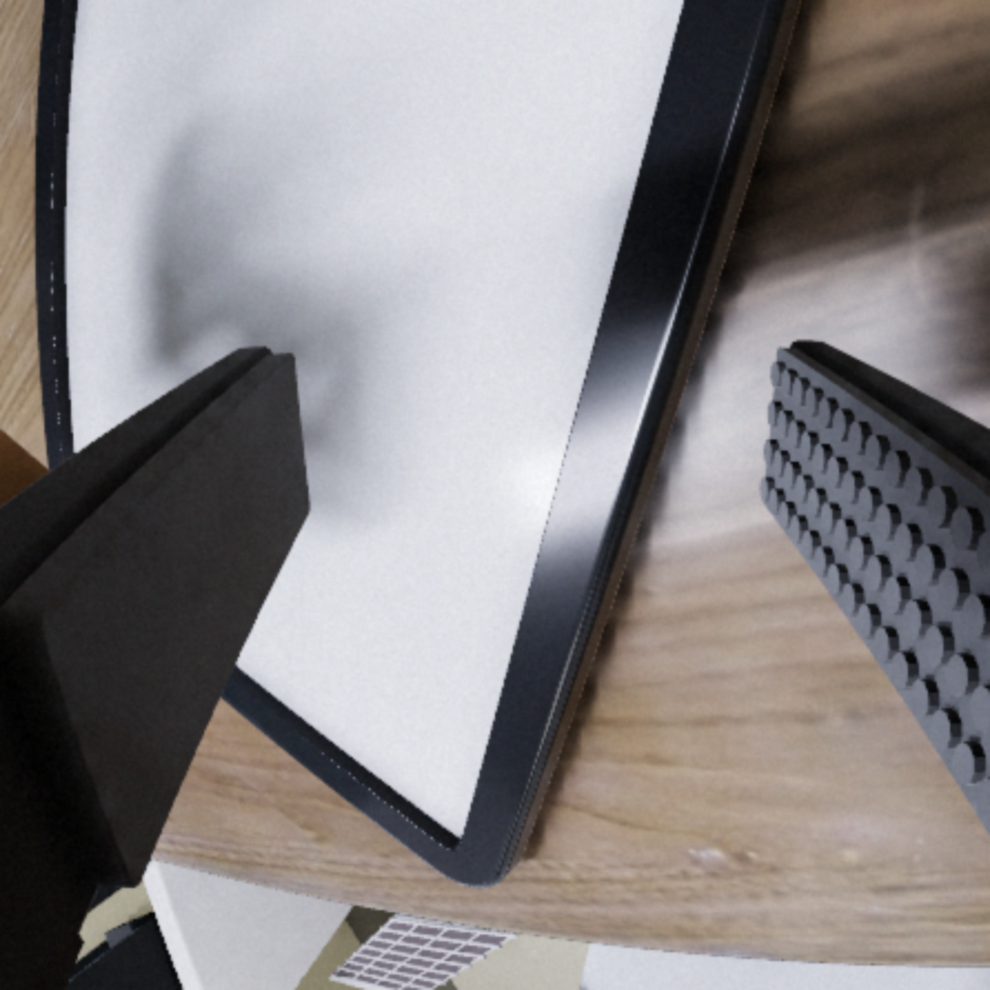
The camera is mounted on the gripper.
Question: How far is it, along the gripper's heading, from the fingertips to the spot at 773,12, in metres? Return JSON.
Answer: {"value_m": 0.021}

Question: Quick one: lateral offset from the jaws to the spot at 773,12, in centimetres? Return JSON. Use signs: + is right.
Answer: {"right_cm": 3.4}

